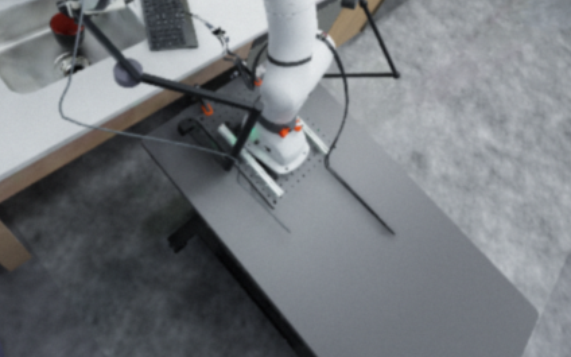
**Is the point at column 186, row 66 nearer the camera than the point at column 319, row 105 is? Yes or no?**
Yes

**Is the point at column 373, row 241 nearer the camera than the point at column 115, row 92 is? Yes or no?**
No

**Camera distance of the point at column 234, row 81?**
4.6 ft

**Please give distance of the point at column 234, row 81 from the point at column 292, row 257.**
1.9 ft

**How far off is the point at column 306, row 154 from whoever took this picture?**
4.4 ft

